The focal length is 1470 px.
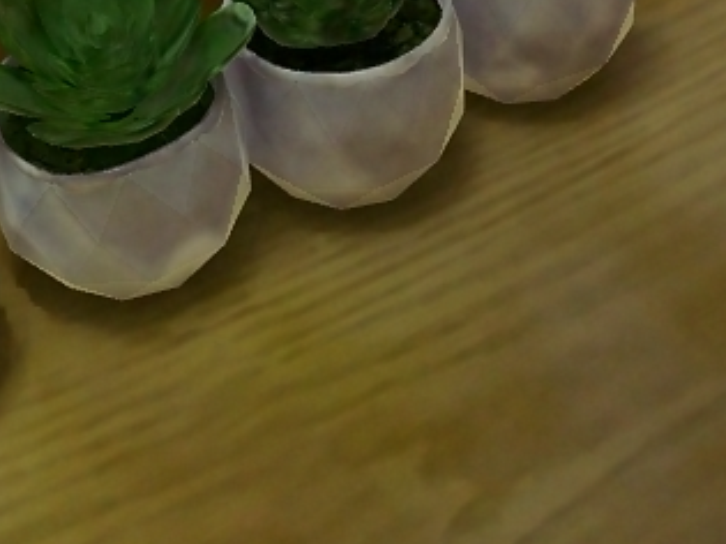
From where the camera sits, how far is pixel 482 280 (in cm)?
36.2

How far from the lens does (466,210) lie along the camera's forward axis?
0.379 meters

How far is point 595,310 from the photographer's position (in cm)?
35.4

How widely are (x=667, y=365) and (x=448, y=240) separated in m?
0.065

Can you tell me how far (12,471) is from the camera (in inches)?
12.89

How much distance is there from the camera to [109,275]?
0.344 metres

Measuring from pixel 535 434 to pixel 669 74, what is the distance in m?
0.133

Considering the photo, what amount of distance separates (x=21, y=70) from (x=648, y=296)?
15.7 cm

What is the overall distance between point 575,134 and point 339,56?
0.077 meters

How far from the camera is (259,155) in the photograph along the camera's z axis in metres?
0.368

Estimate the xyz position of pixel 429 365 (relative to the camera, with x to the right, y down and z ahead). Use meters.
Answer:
(0.016, 0.022, 0.344)

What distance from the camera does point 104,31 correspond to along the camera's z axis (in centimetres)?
33.6

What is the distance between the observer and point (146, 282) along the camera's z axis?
347mm

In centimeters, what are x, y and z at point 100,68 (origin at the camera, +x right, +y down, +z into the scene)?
(-5.9, -4.6, 33.3)

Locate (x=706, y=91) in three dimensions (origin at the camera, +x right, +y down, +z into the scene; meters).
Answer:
(0.095, -0.050, 0.407)

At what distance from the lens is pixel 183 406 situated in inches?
13.31
